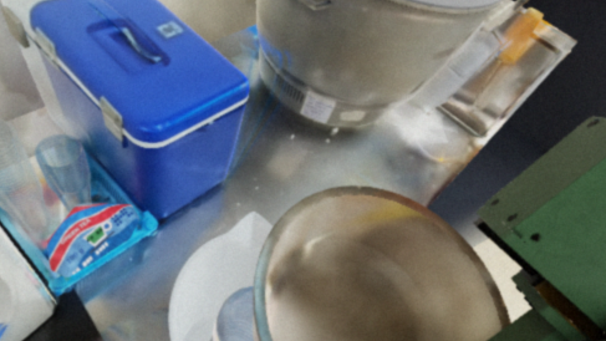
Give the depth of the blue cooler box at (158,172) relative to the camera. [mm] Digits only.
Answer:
572
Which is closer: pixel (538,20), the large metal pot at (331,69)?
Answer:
large metal pot at (331,69)
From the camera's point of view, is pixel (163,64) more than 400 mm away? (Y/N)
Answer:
Y
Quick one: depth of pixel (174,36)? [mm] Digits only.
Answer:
605
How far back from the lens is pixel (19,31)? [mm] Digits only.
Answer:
565
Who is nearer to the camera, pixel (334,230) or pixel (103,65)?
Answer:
pixel (334,230)
